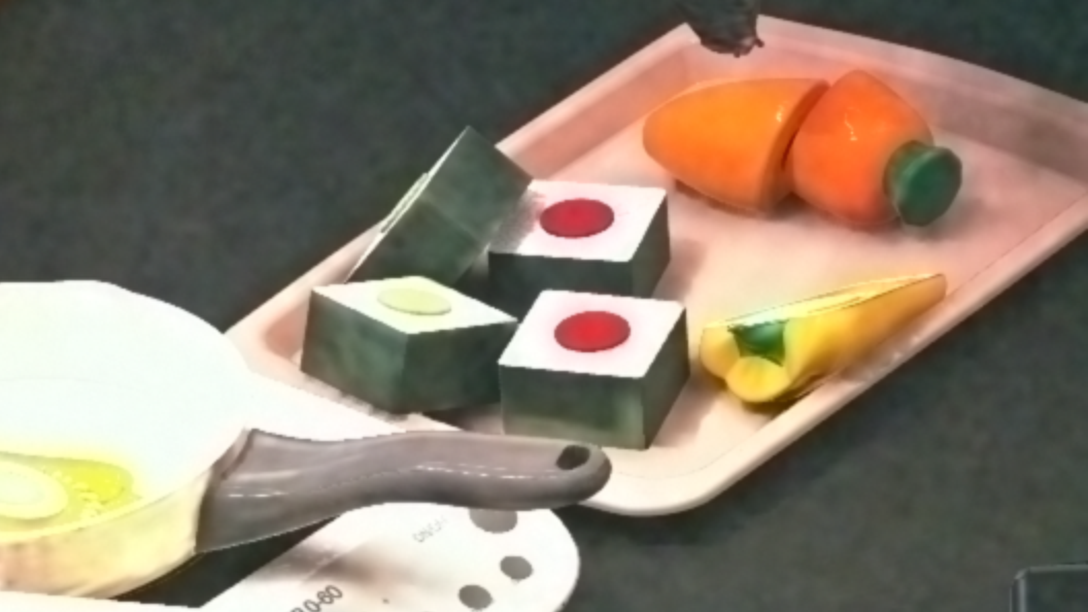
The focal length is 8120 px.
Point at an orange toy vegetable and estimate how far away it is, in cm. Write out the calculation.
Location: (897, 172)
Endpoints: (807, 114), (941, 214)
Size in the image = sqrt((941 - 807)**2 + (214 - 114)**2) = 167 px
Real size ~ 4.1 cm
Depth = focal length * real size / size in the image = 8120 * 4.1 / 167 = 199.4 cm
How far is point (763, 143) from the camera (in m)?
2.015
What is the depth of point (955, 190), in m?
2.013
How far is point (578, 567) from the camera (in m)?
1.866
